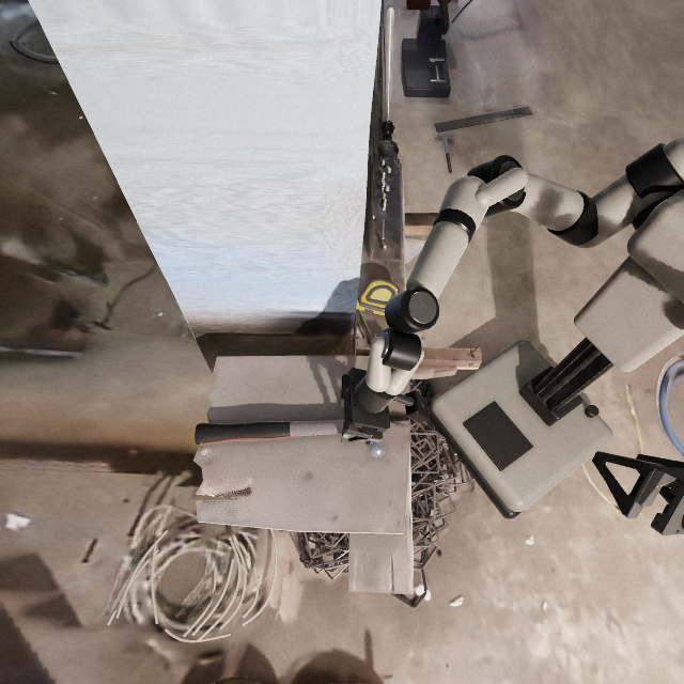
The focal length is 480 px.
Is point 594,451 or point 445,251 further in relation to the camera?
point 594,451

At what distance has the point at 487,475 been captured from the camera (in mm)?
1613

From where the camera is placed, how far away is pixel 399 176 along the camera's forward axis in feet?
3.61

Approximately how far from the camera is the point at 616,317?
99.4 centimetres

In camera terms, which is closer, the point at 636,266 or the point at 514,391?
the point at 636,266

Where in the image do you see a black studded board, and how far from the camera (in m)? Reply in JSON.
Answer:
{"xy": [378, 208], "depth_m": 1.060}

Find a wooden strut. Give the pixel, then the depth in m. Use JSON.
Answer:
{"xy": [464, 359], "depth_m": 1.002}

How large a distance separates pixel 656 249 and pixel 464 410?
97.6 cm

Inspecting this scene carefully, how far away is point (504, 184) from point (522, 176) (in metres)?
0.04

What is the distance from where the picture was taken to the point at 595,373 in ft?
4.30

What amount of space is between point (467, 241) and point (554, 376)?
92.0 centimetres

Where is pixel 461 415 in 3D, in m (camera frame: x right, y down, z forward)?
(0.419, 0.257, 1.681)

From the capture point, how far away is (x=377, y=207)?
1061mm

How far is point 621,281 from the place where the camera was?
3.069 ft

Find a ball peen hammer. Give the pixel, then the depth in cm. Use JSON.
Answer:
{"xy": [204, 430], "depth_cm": 82.7}

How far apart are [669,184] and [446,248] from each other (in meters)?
0.41

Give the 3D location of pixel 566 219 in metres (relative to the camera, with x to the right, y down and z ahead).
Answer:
(0.408, -0.222, 0.867)

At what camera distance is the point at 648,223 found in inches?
31.42

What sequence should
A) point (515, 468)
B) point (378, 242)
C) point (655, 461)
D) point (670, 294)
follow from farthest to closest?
point (515, 468) > point (378, 242) > point (670, 294) > point (655, 461)

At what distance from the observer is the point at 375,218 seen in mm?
1049
